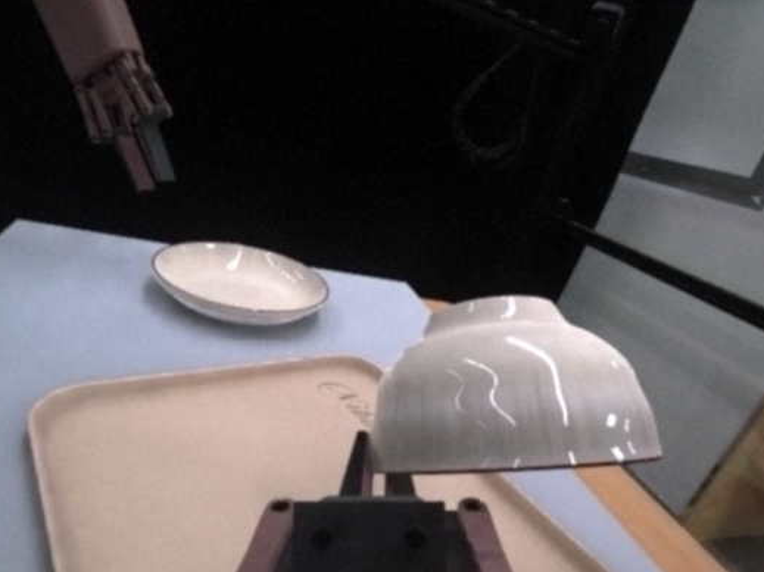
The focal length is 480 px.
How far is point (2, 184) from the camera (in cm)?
120.5
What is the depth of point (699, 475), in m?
1.304
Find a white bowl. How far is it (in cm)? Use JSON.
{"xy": [520, 384], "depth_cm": 15.3}
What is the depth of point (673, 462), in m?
1.375
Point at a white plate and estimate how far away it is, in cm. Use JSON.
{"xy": [200, 268], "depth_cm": 54.7}
